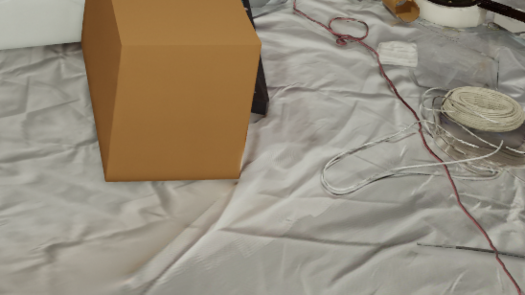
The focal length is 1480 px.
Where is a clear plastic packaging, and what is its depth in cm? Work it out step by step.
Position in the image: (454, 49)
Edges: (416, 41), (494, 67)
Size in the image = √((494 - 416)² + (67 - 41)²) = 82 px
True size ≈ 22.0 cm
Distance = focal length × true size / size in the image = 1480 × 22.0 / 82 = 397.1 cm
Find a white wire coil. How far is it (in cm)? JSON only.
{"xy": [489, 115], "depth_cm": 355.3}
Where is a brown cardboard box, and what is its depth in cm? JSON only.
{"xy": [178, 40], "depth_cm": 310.7}
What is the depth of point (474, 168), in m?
3.424
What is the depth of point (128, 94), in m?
3.120
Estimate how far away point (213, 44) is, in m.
3.108
